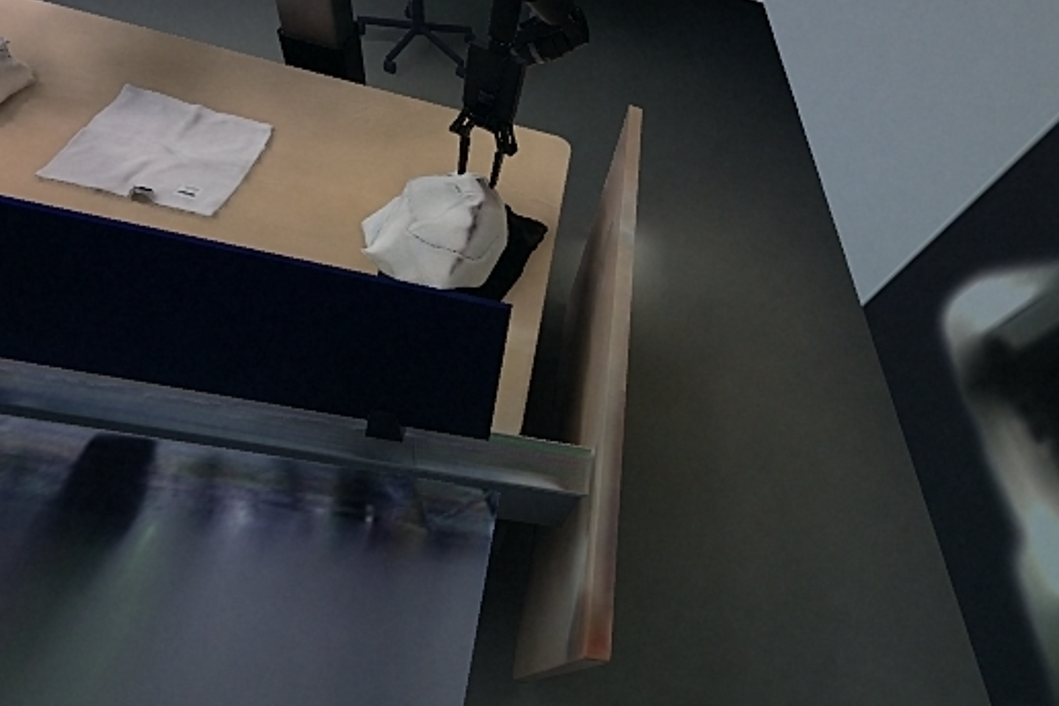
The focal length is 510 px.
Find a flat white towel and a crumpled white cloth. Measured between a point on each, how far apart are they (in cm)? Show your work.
Flat white towel: pixel (214, 152), depth ≈ 104.6 cm
Crumpled white cloth: pixel (454, 210), depth ≈ 97.2 cm
Offset across the image ≈ 52.9 cm
Depth offset = 104.6 − 97.2 = 7.4 cm
Distance = √(offset across the image² + depth offset²) = √(52.9² + 7.4²) = 53.4 cm
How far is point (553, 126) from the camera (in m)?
2.658
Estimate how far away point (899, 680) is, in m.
1.584
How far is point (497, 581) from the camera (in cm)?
145.6
